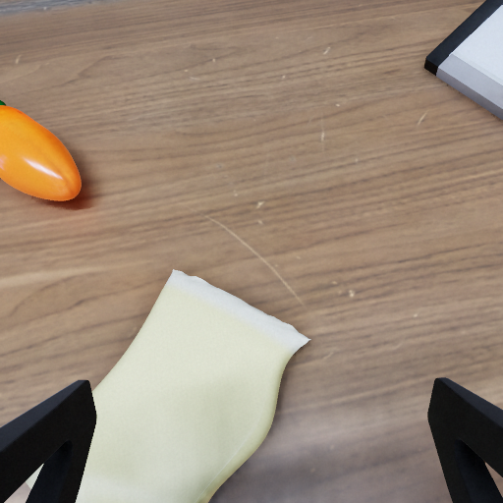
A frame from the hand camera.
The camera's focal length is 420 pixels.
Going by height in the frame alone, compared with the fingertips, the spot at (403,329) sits higher.
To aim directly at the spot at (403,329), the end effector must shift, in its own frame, down.
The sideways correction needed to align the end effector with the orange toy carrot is 11 centimeters to the left.
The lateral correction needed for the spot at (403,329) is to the right.
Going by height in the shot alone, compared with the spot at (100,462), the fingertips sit higher.
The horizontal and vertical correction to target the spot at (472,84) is 14 centimeters to the right and 7 centimeters up.
